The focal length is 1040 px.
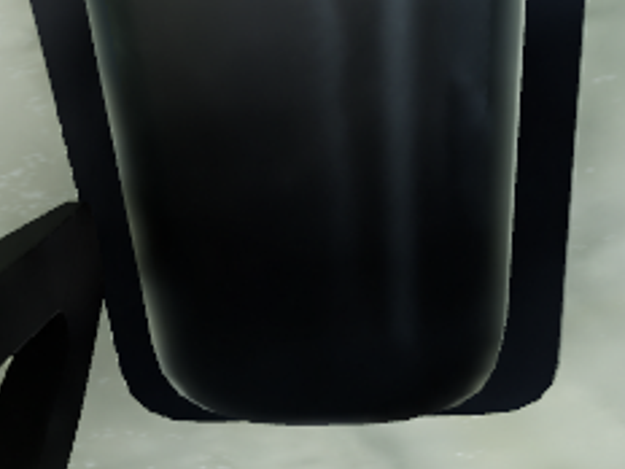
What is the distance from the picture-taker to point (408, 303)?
0.432ft

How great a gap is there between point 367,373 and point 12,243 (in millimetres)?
49

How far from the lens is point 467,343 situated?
0.137 metres

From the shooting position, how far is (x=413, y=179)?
119mm

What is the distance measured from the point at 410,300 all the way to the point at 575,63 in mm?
41

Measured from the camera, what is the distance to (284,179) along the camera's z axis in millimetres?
121

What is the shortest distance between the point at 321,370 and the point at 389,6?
5.4cm

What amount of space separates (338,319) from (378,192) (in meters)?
0.021

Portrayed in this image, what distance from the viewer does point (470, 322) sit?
13.5cm

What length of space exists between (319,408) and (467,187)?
1.61 inches

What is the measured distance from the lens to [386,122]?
4.52 inches

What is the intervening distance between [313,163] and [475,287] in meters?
0.028

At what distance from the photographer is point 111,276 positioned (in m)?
0.170

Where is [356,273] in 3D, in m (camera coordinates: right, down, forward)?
(0.006, 0.005, 0.129)

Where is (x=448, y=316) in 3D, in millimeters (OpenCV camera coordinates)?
(17, 10, 133)

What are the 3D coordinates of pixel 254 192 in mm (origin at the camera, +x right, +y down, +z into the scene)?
(-7, -5, 122)

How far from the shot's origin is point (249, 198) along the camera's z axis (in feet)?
0.403

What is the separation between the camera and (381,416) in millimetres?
147
